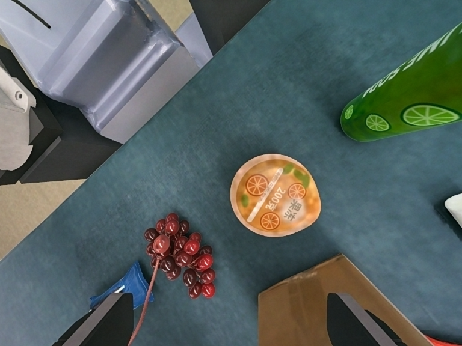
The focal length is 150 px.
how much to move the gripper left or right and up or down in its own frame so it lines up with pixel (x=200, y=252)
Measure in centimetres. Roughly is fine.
5 centimetres to the left, then 6 centimetres down.

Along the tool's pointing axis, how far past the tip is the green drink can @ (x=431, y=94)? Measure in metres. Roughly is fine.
0.02 metres.

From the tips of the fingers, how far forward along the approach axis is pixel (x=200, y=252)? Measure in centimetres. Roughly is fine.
15 centimetres.

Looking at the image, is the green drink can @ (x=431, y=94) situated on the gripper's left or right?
Right.

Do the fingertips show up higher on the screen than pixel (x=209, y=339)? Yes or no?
Yes.

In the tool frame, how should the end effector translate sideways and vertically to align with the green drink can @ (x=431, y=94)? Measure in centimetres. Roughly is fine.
12 centimetres to the right, then 11 centimetres up.

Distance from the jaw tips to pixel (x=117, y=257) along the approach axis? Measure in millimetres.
192 millimetres.

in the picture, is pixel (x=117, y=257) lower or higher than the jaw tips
Higher.

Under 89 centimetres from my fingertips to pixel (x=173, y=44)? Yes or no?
Yes.

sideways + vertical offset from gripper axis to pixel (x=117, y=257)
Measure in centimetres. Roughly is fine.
20 centimetres to the left, then 10 centimetres down.

